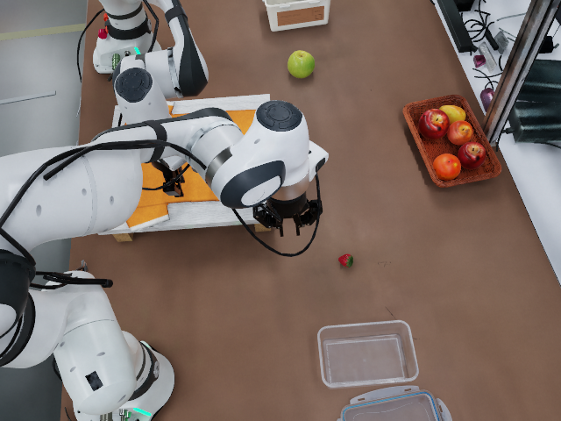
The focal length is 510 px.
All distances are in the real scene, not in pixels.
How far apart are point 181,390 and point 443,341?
0.608 m

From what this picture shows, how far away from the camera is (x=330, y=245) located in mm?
1324

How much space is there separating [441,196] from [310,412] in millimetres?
657

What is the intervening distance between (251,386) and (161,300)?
0.309 metres

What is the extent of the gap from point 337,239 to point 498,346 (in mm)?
451

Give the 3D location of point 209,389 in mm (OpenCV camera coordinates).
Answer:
(-159, 403, 1155)

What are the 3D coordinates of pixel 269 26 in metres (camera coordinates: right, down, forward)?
(-0.038, -0.633, 1.770)

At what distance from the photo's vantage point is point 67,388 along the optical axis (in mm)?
801

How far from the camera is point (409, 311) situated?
4.007 ft

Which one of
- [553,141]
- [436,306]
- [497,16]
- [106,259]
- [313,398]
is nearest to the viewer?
[313,398]

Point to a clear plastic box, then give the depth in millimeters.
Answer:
[386, 361], 1161 millimeters

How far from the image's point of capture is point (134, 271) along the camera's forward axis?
131.7 centimetres

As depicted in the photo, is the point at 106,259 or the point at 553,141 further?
the point at 553,141

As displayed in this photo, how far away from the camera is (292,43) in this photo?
172.1cm

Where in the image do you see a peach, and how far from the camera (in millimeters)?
[459,137], 1407 millimeters

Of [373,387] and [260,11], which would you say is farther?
[260,11]

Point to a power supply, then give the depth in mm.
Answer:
[527, 118], 1430 mm

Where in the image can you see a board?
[194,213]

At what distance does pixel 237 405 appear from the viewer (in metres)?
1.134

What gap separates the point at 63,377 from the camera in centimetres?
80.7

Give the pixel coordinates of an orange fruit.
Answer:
(448, 171)

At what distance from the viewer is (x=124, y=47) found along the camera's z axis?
1.608m

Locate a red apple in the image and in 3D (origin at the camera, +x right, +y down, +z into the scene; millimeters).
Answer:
(433, 130), at (420, -220, 1407)
